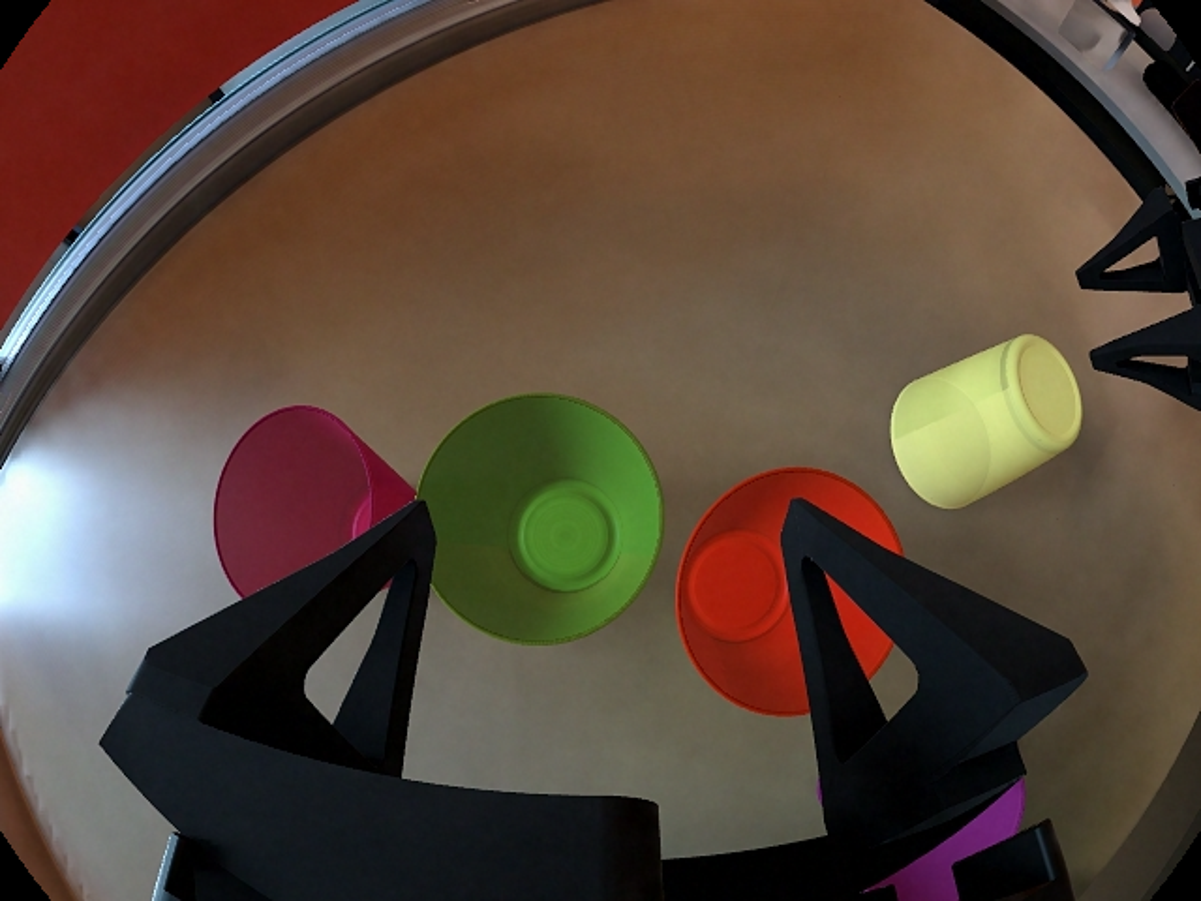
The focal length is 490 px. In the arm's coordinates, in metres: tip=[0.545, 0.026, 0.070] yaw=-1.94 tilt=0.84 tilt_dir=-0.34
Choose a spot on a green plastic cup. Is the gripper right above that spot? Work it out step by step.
Green plastic cup: pixel (545, 560)
Where the gripper would land: (614, 543)
Gap right in the image ~ -0.033 m
Gap up in the image ~ -0.007 m
Image right, in the arm's axes = (cos(yaw), sin(yaw)) = (cos(-1.94), sin(-1.94)) = (-0.361, -0.933)
Image up, in the arm's axes = (-sin(yaw), cos(yaw)) = (0.933, -0.361)
Move = gap right * image right + gap up * image up = -0.033 * (-0.361, -0.933) + (-0.007) * (0.933, -0.361) = (0.005, 0.033) m
Target = tip + move = (0.545, 0.026) + (0.005, 0.033) = (0.550, 0.059) m
Length of the move = sqrt(0.005**2 + 0.033**2) = 0.033 m
Lined up (within 0.02 m)? 0.033 >= 0.02, so no
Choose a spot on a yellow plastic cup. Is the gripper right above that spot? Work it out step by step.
Yellow plastic cup: pixel (961, 451)
Where the gripper would land: (614, 543)
Gap right in the image ~ 0.160 m
Gap up in the image ~ 0.031 m
Image right, in the arm's axes = (cos(yaw), sin(yaw)) = (cos(-1.94), sin(-1.94)) = (-0.361, -0.933)
Image up, in the arm's axes = (-sin(yaw), cos(yaw)) = (0.933, -0.361)
Move = gap right * image right + gap up * image up = 0.160 * (-0.361, -0.933) + 0.031 * (0.933, -0.361) = (-0.029, -0.160) m
Target = tip + move = (0.545, 0.026) + (-0.029, -0.160) = (0.516, -0.134) m
Length of the move = sqrt((-0.029)**2 + (-0.160)**2) = 0.163 m
Lined up (within 0.02 m)? 0.163 >= 0.02, so no
